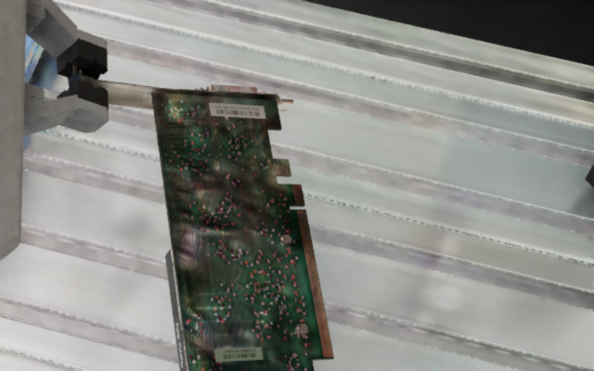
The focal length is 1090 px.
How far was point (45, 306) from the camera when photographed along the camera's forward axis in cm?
54.3

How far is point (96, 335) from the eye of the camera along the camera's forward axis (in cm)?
55.0

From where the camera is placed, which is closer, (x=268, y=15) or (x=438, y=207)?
(x=438, y=207)

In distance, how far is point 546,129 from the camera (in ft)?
1.940

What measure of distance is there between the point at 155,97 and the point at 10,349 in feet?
0.485

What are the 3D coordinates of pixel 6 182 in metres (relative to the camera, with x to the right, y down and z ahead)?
(-0.111, -0.001, 0.416)

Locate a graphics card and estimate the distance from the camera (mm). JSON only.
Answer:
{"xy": [202, 139], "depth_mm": 495}

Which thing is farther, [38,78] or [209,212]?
[38,78]

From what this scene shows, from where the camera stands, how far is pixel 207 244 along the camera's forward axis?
472mm

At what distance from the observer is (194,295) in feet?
1.505

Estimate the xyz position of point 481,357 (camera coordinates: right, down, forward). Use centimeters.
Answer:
(9.3, 8.7, 54.7)

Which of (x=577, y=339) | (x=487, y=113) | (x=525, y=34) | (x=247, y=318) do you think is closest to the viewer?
(x=247, y=318)

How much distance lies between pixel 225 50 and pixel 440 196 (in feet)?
0.476

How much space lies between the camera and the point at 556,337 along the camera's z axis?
0.540 m

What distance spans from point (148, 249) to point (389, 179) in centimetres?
13.6

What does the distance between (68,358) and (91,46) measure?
15.5cm

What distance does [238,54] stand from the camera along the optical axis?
0.610 metres

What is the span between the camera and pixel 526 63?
610 millimetres
